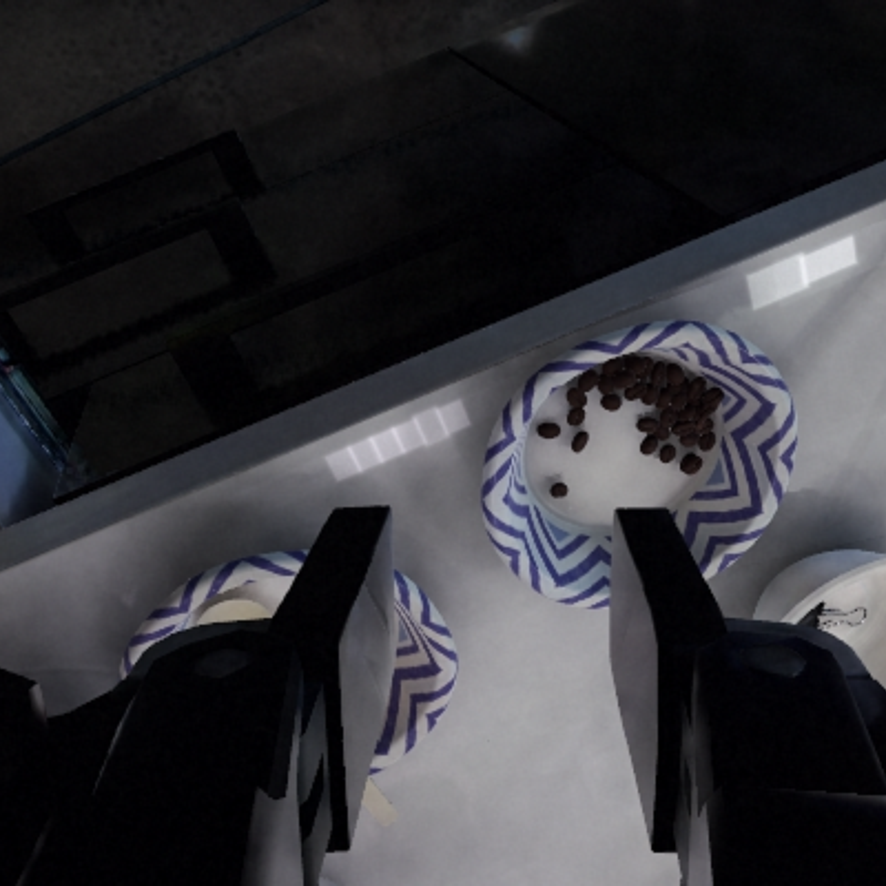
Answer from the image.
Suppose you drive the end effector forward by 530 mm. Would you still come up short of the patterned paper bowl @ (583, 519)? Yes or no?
No.
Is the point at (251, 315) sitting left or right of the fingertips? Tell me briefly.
Left, no doubt.
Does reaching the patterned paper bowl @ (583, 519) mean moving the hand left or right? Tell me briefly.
Right, that's it.
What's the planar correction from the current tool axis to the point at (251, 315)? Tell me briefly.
Shift 136 mm to the left and 22 mm down.
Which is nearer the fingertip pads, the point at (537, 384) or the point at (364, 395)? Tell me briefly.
The point at (537, 384) — that one's closer.
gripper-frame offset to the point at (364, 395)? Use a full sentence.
Move the gripper 66 mm to the left, 49 mm down and 316 mm forward.
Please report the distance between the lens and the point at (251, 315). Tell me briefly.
501 mm.
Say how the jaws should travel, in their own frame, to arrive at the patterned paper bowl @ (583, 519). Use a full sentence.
It's 39 mm to the right, 117 mm down and 334 mm forward in the gripper's frame.
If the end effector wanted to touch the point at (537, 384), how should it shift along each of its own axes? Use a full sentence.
You'd move 13 mm to the right, 34 mm down and 271 mm forward.
